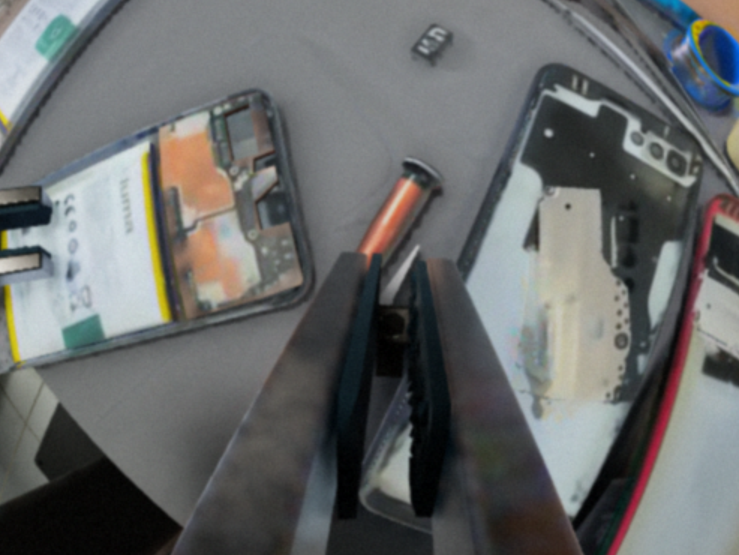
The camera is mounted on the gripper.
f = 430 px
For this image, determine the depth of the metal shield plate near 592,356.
~11.5 centimetres.

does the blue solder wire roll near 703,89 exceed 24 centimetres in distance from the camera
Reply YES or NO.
NO.

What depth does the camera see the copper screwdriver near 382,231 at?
~11.8 centimetres.

